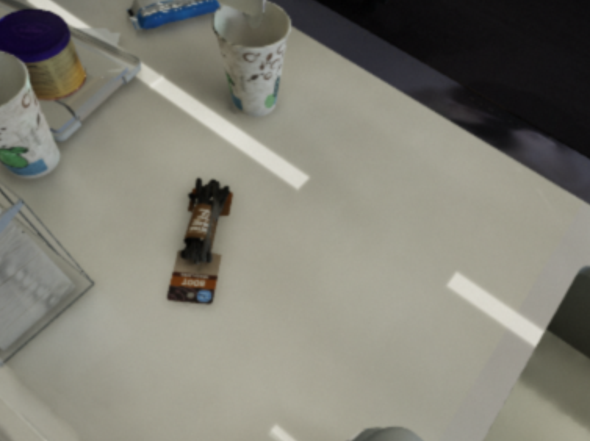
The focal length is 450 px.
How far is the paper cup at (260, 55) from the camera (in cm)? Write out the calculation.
Physical size ≈ 7.5 cm
Opposite edges: (223, 65), (284, 49)
Apparent size = √((284 − 223)² + (65 − 49)²) = 63 px
Distance = focal length × physical size / apparent size = 450 × 7.5 / 63 = 53.6 cm
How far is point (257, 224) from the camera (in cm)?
52.9
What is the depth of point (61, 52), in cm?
53.8
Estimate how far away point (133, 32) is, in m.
0.65
